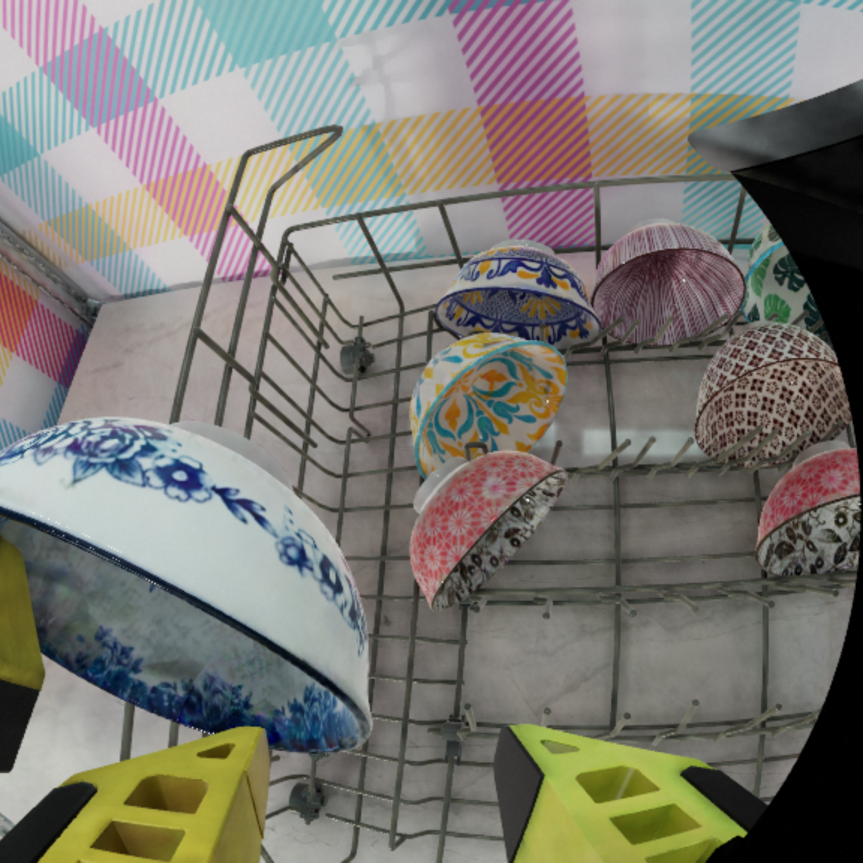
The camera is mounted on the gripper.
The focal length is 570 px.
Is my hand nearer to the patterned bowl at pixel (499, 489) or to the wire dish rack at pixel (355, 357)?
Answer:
patterned bowl
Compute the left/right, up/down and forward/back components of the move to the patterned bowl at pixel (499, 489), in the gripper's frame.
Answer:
Right 72 millimeters, down 33 millimeters, forward 199 millimeters.
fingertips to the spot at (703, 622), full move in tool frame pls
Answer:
Right 250 millimeters, down 152 millimeters, forward 214 millimeters.
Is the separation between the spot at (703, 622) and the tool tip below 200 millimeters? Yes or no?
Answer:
No.
